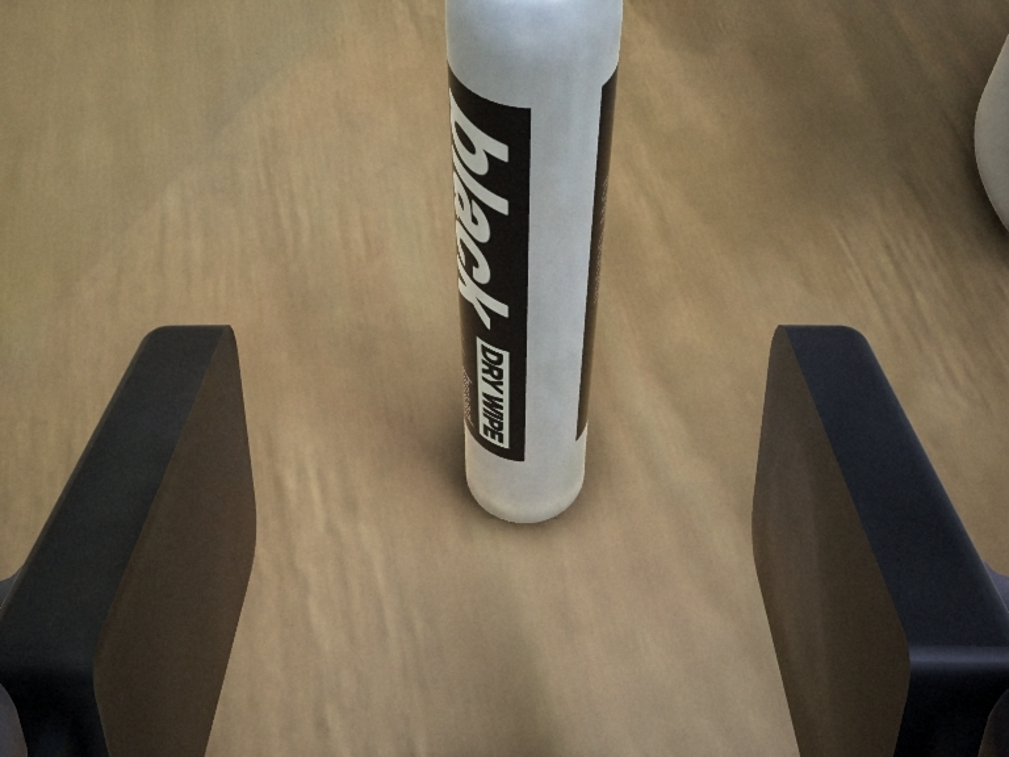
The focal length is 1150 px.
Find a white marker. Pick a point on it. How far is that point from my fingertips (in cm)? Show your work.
Where the fingertips would meet: at (501, 425), depth ≈ 9.3 cm
White marker: at (543, 289), depth ≈ 12.8 cm
Forward = object depth - fingertip depth = 12.8 - 9.3 = 3.5 cm
Right of the fingertips ≈ 0.5 cm
Down from the fingertips ≈ -1.4 cm
Straight-line distance = sqrt(forward^2 + right^2 + down^2) = sqrt(3.5^2 + 0.5^2 + (-1.4)^2) = 3.8 cm
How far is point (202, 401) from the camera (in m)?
0.077
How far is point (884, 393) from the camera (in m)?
0.076
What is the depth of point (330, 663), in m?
0.161
